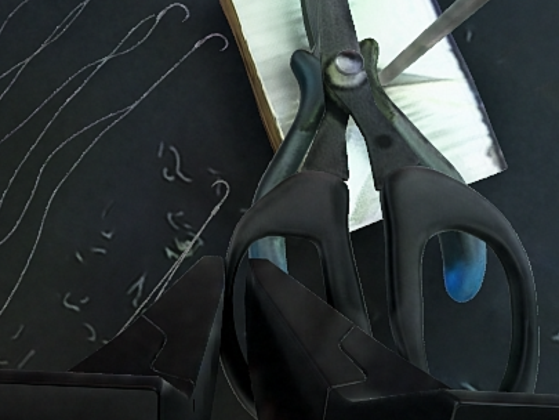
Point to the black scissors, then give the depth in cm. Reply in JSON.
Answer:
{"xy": [432, 199], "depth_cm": 11.1}

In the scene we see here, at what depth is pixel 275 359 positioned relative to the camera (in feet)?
0.27

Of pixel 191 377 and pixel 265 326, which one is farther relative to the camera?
pixel 265 326

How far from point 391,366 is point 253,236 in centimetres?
4.6

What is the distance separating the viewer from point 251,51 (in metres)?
0.18

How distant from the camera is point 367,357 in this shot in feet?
0.23

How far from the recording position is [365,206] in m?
0.18

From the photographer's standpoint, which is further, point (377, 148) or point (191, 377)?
point (377, 148)

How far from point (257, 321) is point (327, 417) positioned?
0.03 m

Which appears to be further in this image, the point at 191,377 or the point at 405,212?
the point at 405,212

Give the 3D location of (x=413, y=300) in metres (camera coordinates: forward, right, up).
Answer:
(0.107, 0.025, -0.017)

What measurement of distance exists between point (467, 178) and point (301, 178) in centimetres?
9.6

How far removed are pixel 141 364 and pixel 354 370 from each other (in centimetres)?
2.6

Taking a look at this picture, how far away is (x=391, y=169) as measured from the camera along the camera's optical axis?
11.4 centimetres

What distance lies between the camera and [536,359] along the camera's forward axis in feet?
0.35

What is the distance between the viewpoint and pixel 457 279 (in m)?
0.17

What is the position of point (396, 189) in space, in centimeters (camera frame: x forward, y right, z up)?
(11.1, 2.4, 0.4)

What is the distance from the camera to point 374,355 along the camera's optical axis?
7.0 centimetres
